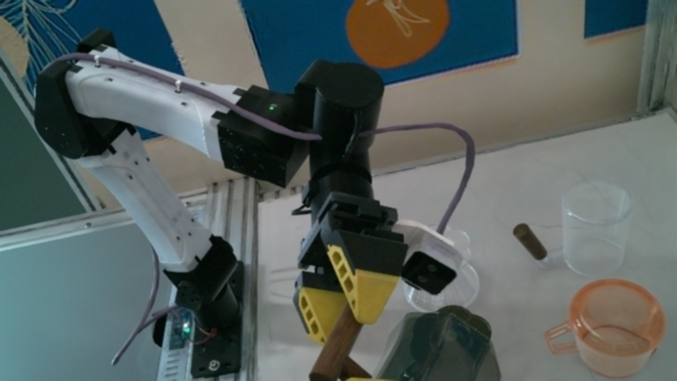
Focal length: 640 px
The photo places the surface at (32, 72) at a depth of 40.2 inches.
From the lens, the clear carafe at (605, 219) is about 31.4 inches away.
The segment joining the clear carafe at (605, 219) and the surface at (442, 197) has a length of 11.8 inches.
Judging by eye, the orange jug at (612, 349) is 27.7 inches from the camera.
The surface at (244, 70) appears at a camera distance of 41.2 inches.
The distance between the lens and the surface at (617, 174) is 39.6 inches.
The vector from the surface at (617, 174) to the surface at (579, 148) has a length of 3.3 inches.
